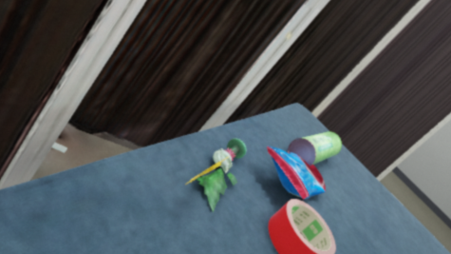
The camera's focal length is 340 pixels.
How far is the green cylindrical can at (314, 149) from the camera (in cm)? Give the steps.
True size ≈ 6.5 cm
Edges: (311, 135), (317, 162)
Size in the image = √((317 − 311)² + (162 − 135)²) = 28 px
Distance = focal length × true size ÷ size in the image = 340 × 6.5 ÷ 28 = 78.9 cm
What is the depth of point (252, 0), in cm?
106.2
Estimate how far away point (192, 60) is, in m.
1.131
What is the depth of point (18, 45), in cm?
43.7
